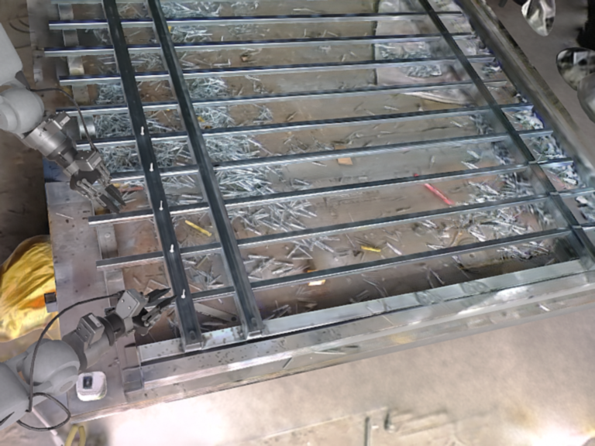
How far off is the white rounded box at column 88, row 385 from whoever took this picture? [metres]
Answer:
1.31 m
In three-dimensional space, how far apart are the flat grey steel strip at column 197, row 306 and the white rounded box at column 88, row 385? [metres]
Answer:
0.31 m
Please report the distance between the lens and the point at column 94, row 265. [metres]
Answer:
1.52 m
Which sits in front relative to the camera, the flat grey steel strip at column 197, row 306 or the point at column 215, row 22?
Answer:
the flat grey steel strip at column 197, row 306
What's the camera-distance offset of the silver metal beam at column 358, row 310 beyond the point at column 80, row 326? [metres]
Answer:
0.41 m
